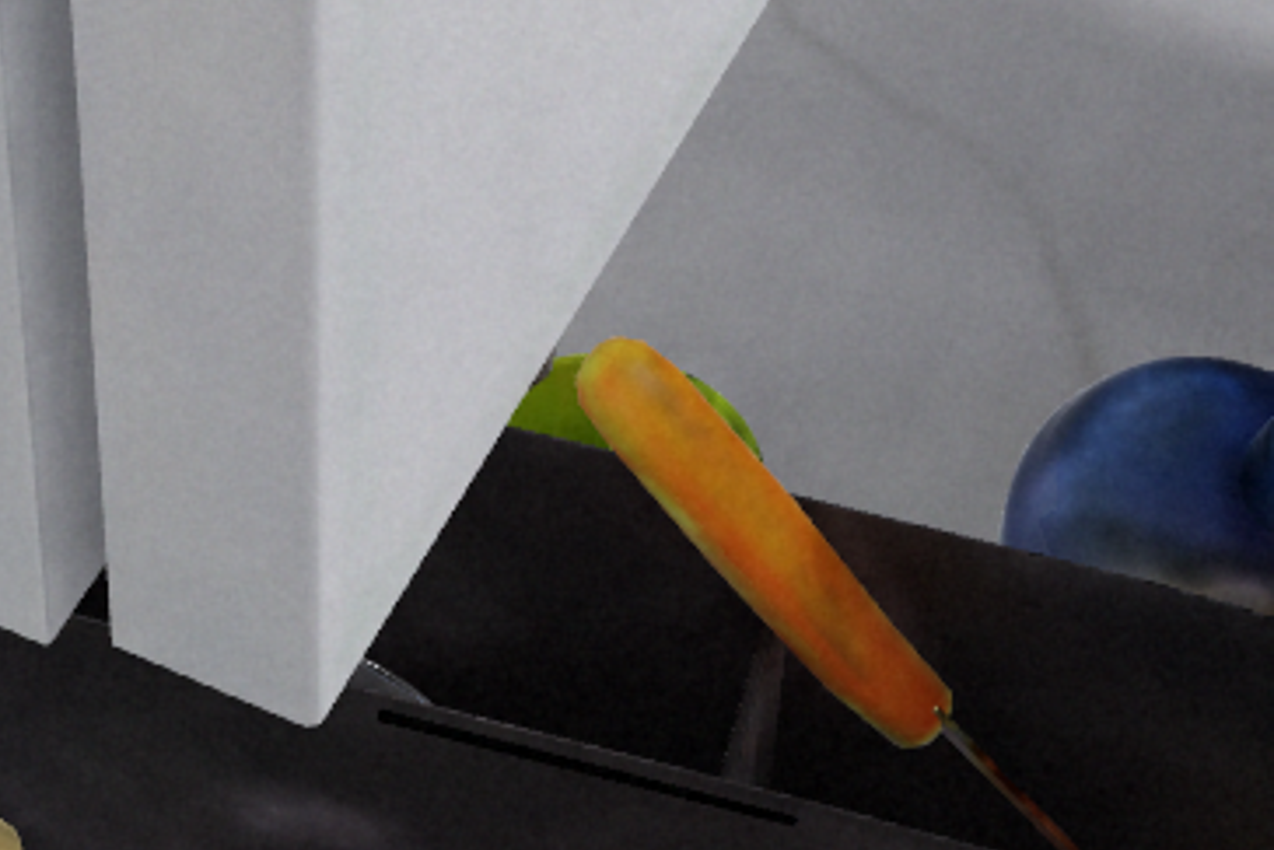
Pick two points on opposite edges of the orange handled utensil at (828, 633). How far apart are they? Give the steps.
Actual size ≈ 1.4 cm
Edge pixels: (798, 659), (871, 597)
Apparent size = √((871 - 798)² + (659 - 597)²) = 96 px
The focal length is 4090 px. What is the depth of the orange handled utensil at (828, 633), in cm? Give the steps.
Depth = focal length · actual size / apparent size = 4090 · 1.4 / 96 = 59.6 cm
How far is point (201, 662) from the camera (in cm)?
33.0
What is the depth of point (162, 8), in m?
0.278
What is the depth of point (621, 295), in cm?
85.2
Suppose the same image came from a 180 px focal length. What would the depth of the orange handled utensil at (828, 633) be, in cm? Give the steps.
Depth = focal length · actual size / apparent size = 180 · 1.4 / 96 = 2.6 cm
